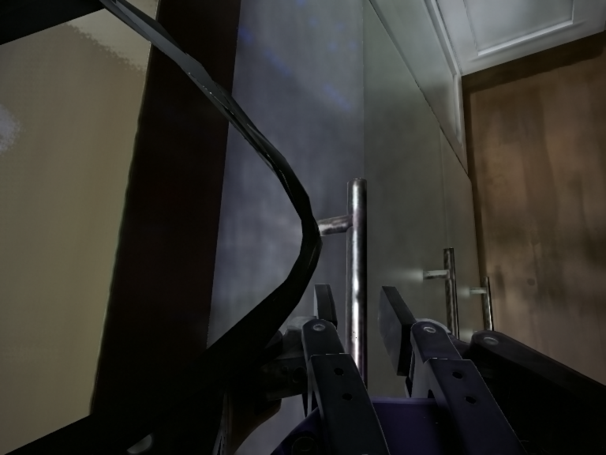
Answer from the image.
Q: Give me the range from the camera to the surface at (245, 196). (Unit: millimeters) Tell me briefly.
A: About 169 millimetres from the camera.
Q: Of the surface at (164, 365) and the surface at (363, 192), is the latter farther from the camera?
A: Yep
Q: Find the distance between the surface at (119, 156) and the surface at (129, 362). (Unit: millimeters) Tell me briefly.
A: That's roughly 67 millimetres.
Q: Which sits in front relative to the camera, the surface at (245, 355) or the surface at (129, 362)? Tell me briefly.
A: The surface at (245, 355) is closest.
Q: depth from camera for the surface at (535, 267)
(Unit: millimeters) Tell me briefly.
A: Close to 823 millimetres.
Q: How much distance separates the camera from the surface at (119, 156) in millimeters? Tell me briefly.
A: Estimated at 118 millimetres.
